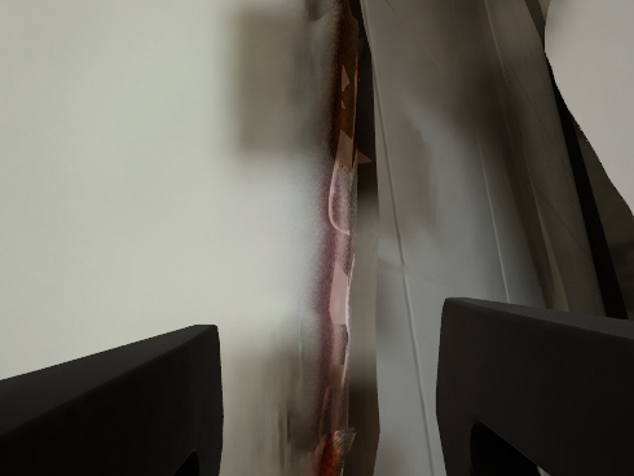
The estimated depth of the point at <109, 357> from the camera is 4 centimeters.
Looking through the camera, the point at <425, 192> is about 35 centimeters away.
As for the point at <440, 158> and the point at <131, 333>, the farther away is the point at <440, 158>.
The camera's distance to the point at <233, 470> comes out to 10 centimeters.
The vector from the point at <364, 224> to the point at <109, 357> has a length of 10 centimeters.
